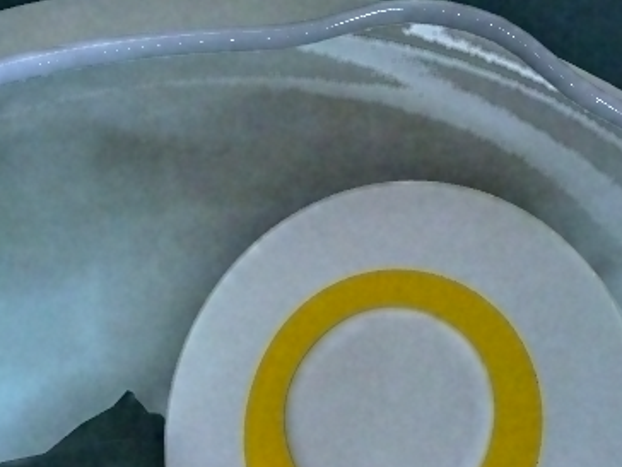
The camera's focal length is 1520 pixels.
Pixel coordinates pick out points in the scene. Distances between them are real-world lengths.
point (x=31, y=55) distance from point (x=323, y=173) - 4.2 centimetres
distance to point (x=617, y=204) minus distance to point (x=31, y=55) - 3.4 centimetres
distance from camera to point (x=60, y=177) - 12.5 centimetres
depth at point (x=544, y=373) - 10.9 centimetres
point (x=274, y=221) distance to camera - 13.0 centimetres
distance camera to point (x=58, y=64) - 9.1 centimetres
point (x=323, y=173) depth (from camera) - 12.8 centimetres
